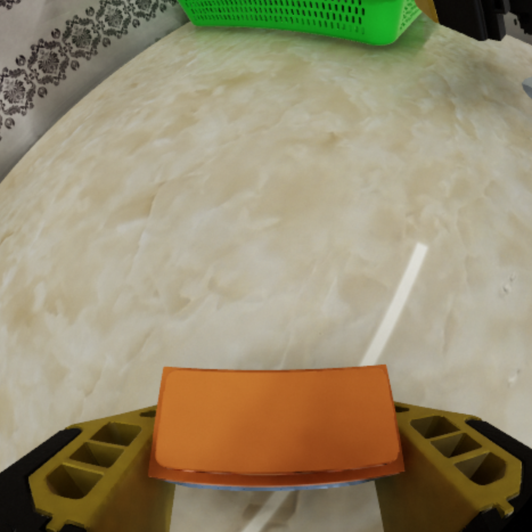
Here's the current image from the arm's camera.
Which way to the green plastic basket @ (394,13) from the tool tip, left or right?
right

how much further forward from the jaw tips to the green plastic basket
No need to be exact. Write numbers in words.
twenty-three centimetres

Which way, up or down in its own camera frame, should the end effector shift to point directly at the green plastic basket?
up

